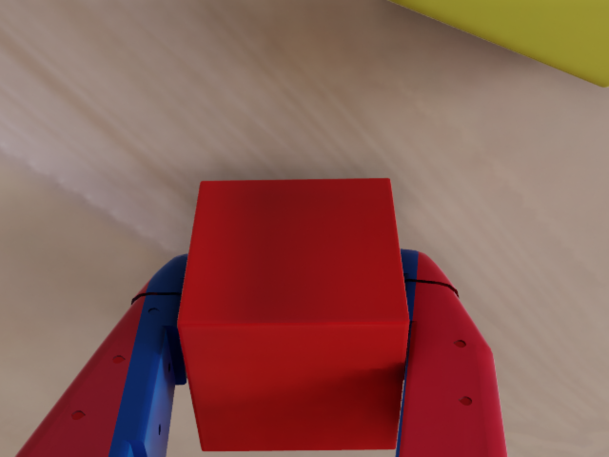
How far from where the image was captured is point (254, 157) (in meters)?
0.143

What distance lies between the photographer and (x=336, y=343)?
0.103 m

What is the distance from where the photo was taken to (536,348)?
17.8 centimetres

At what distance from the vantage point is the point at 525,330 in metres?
0.174

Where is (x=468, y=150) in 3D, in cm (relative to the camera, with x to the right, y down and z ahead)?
(3.0, -1.4, 14.2)

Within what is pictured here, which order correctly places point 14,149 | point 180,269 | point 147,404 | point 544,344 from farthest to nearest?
point 544,344, point 14,149, point 180,269, point 147,404

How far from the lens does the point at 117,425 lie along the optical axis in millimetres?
98

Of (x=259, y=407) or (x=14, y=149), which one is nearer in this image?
(x=259, y=407)

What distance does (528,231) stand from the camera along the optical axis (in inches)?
6.10

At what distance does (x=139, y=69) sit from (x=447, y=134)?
0.055 meters

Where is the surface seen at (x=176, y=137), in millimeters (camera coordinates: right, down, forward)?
(-23, -16, 140)

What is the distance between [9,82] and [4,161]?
0.017 metres

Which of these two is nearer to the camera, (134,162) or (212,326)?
(212,326)

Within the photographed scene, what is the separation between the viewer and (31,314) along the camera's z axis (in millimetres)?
170

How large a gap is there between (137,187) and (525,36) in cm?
8.1

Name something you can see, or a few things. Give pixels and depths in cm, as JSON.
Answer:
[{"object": "red cube", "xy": [275, 340], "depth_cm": 10.3}]

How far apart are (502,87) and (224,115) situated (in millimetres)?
49

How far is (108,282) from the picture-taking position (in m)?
0.164
